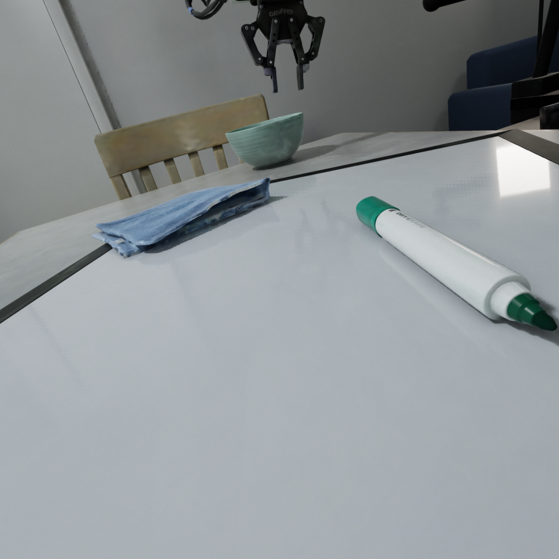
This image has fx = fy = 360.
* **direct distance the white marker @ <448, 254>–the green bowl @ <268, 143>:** 532mm
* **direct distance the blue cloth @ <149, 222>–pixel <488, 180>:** 300mm
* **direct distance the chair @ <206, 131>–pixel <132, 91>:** 1369mm
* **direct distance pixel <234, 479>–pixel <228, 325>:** 82mm
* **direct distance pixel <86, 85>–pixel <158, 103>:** 355mm
